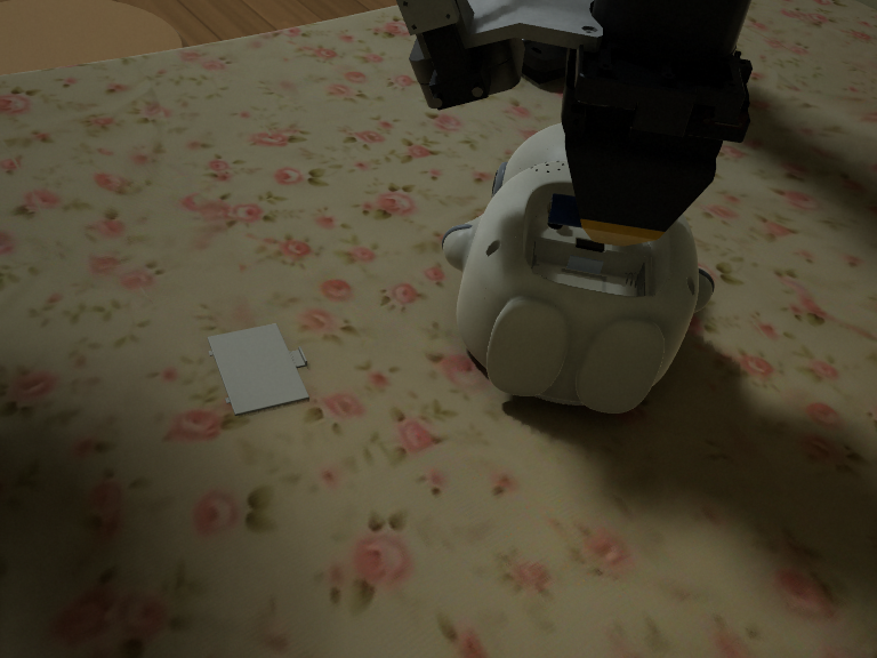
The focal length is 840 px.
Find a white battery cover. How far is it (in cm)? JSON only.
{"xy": [267, 371], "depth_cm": 42.1}
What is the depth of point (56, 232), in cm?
48.2
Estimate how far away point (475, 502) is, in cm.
38.0
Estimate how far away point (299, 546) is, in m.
0.35
